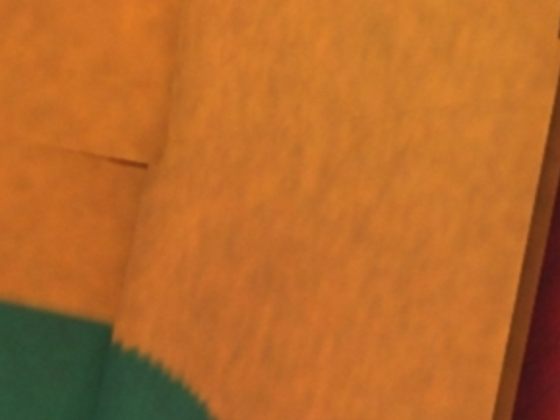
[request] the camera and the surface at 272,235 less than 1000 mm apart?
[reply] yep
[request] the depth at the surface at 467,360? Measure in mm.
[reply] 534
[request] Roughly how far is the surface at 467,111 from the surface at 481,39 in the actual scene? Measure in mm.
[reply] 8
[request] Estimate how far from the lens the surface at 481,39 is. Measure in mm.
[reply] 548
